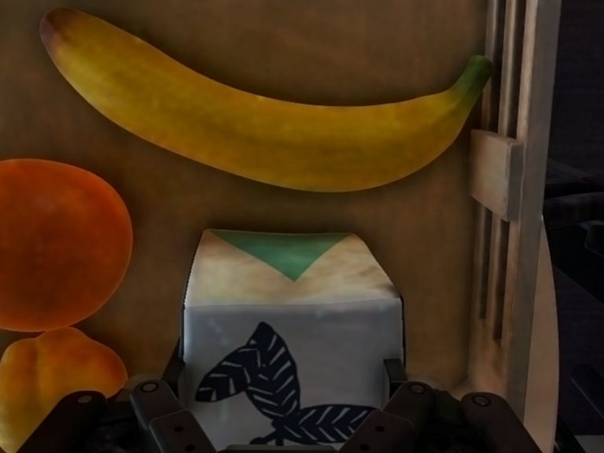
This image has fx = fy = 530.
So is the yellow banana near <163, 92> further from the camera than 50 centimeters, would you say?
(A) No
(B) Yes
A
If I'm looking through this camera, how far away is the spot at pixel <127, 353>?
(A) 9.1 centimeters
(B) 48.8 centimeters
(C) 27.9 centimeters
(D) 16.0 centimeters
C
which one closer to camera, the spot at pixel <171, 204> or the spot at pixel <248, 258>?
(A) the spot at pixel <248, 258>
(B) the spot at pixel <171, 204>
A
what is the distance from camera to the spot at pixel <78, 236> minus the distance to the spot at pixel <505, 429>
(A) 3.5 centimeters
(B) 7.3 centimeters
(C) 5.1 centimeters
C
